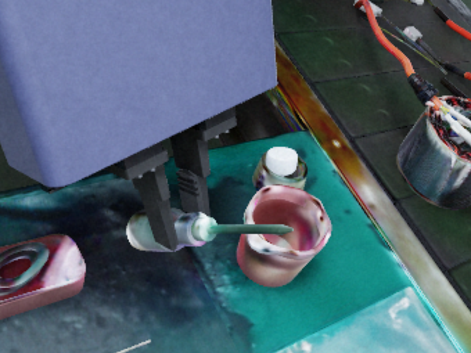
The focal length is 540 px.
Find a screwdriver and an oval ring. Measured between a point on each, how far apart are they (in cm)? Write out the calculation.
Screwdriver: at (141, 236), depth ≈ 34.0 cm
Oval ring: at (2, 284), depth ≈ 37.1 cm
Difference across the image ≈ 11.2 cm
Depth difference = 37.1 - 34.0 = 3.1 cm
Straight-line distance = √(difference across the image² + depth difference²) = √(11.2² + 3.1²) = 11.6 cm
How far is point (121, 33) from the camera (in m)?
0.230
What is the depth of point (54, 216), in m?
0.468
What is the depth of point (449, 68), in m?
0.843
